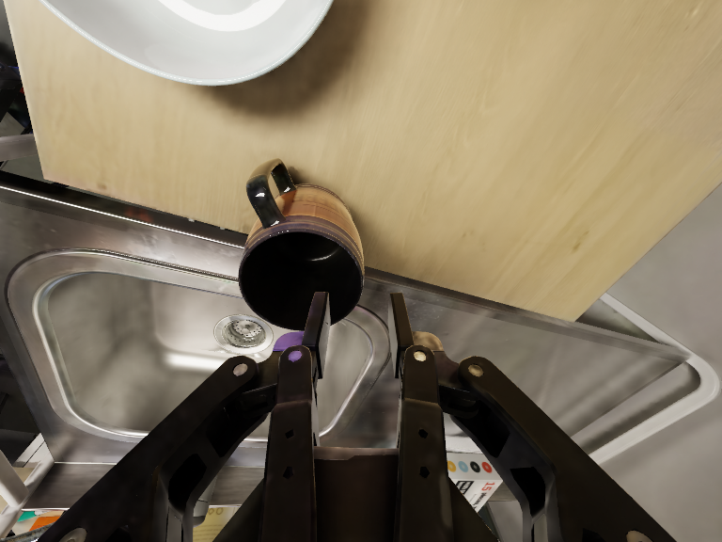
I'd like the distance from the camera to the sink strainer at column 251, row 333. A rough figure will do. Reply in plain English.
Answer: It's about 59 cm away.
Find which of the spot at pixel column 243, row 15 and the spot at pixel column 490, row 385 lies farther from the camera. Reply in plain English.
Answer: The spot at pixel column 243, row 15, I'd say.
distance from camera to the spot at pixel column 213, row 513? A rough figure will do. Reply in plain English.
Answer: Depth: 56 cm.
